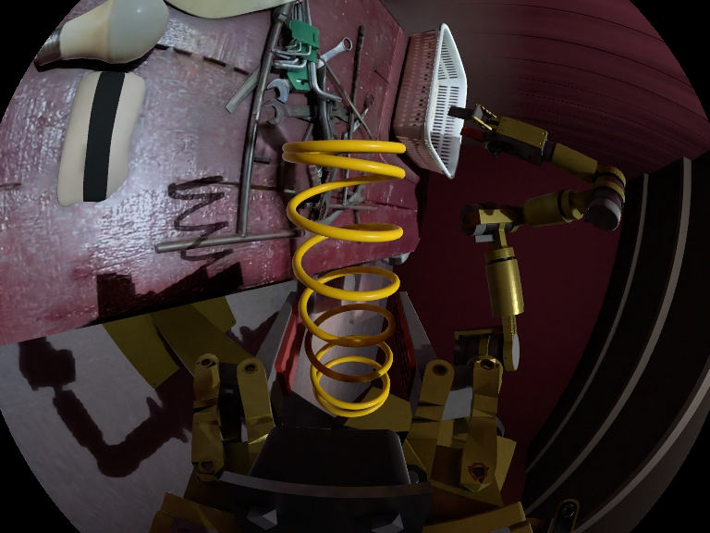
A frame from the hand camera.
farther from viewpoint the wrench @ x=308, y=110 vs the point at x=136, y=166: the wrench @ x=308, y=110
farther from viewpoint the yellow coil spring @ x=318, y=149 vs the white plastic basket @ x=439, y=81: the white plastic basket
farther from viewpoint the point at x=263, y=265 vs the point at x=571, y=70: the point at x=571, y=70
